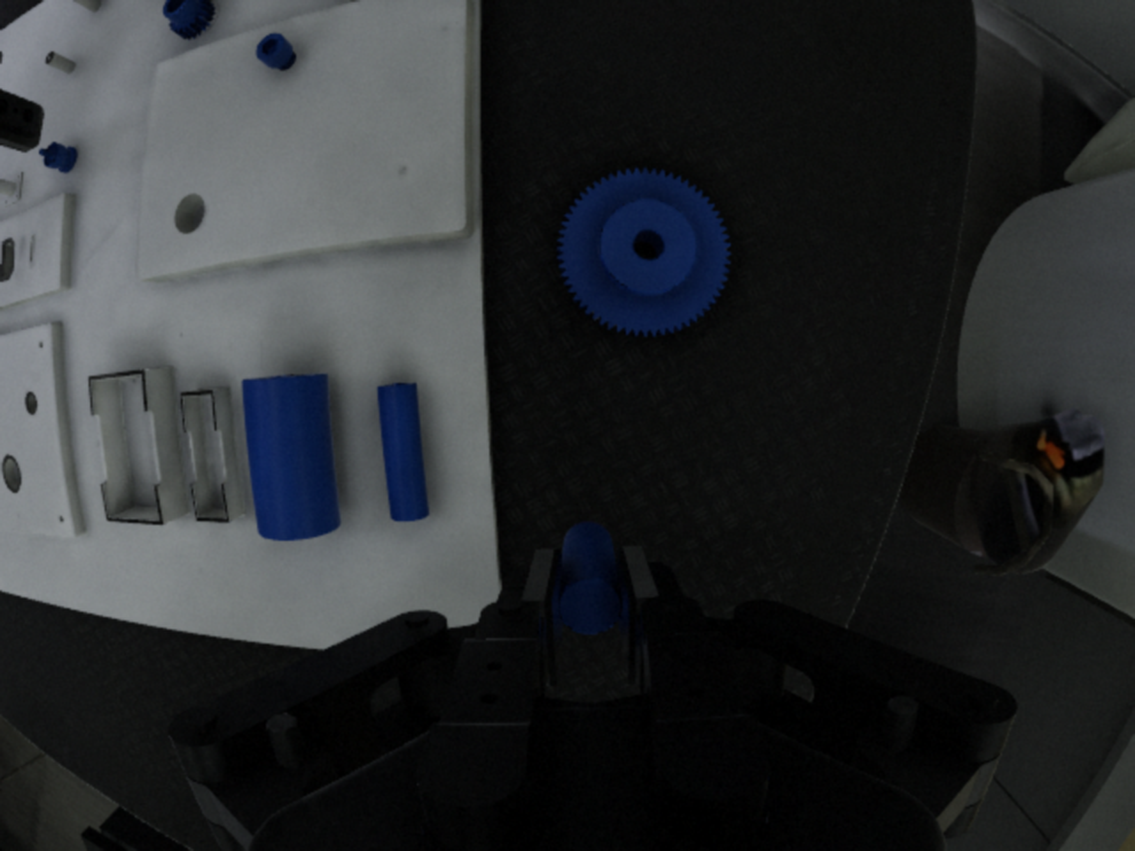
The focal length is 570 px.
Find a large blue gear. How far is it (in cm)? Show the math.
Location: (630, 296)
Opposite edges: (559, 252), (730, 252)
Size in the image = 730 - 559 = 171 px
Real size ~ 6.2 cm
Depth = focal length * real size / size in the image = 570 * 6.2 / 171 = 20.7 cm
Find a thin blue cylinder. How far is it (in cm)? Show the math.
Location: (403, 483)
Opposite edges: (396, 383), (409, 521)
Size in the image = sqrt((409 - 396)**2 + (521 - 383)**2) = 139 px
Real size ~ 5.0 cm
Depth = focal length * real size / size in the image = 570 * 5.0 / 139 = 20.5 cm
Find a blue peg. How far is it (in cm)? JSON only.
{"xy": [589, 555], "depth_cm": 15.1}
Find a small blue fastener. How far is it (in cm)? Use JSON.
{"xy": [282, 55], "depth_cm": 16.7}
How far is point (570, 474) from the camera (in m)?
0.22
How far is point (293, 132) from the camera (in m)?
0.18
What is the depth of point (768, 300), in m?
0.21
